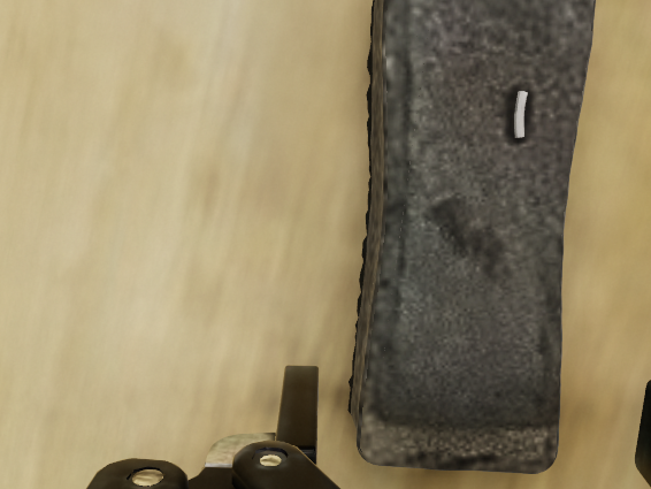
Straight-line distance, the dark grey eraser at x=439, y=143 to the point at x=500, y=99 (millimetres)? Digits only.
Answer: 17
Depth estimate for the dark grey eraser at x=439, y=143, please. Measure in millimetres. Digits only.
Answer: 175
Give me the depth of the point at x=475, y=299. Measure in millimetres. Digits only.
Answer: 178
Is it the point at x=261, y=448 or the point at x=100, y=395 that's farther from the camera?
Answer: point at x=100, y=395
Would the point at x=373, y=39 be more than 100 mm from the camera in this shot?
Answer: yes
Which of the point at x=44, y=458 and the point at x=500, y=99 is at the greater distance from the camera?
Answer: point at x=44, y=458
